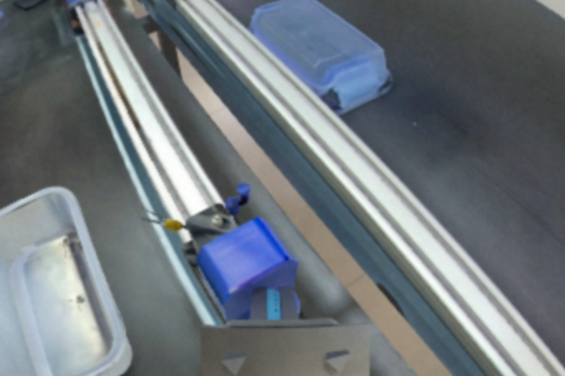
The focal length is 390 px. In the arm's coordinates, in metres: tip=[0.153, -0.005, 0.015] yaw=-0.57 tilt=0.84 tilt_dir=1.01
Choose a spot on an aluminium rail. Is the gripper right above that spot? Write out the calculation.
Aluminium rail: at (509, 368)
Going straight down, the gripper lands at: (272, 320)
Error right in the picture ≈ 0.143 m
Error up in the picture ≈ -0.038 m
Picture right, in the arm's axes = (cos(yaw), sin(yaw)) = (cos(-0.57), sin(-0.57)) = (0.842, -0.540)
Picture up, in the arm's axes = (-sin(yaw), cos(yaw)) = (0.540, 0.842)
Move = error right × picture right + error up × picture up = 0.143 × (0.842, -0.540) + (-0.038) × (0.540, 0.842) = (0.100, -0.109) m
New position = tip + move = (0.153, -0.005) + (0.100, -0.109) = (0.253, -0.114) m
Distance to move = √(0.100² + (-0.109)²) = 0.148 m
Lined up (within 0.02 m)? 0.148 ≥ 0.02, so no
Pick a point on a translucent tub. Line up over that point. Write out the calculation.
Translucent tub: at (24, 275)
Going straight down, the gripper lands at: (272, 320)
Error right in the picture ≈ -0.193 m
Error up in the picture ≈ 0.036 m
Picture right, in the arm's axes = (cos(yaw), sin(yaw)) = (cos(-0.57), sin(-0.57)) = (0.842, -0.540)
Picture up, in the arm's axes = (-sin(yaw), cos(yaw)) = (0.540, 0.842)
Move = error right × picture right + error up × picture up = -0.193 × (0.842, -0.540) + 0.036 × (0.540, 0.842) = (-0.143, 0.135) m
New position = tip + move = (0.153, -0.005) + (-0.143, 0.135) = (0.010, 0.130) m
Distance to move = √((-0.143)² + 0.135²) = 0.197 m
Lined up to begin with (within 0.02 m)? 0.197 ≥ 0.02, so no
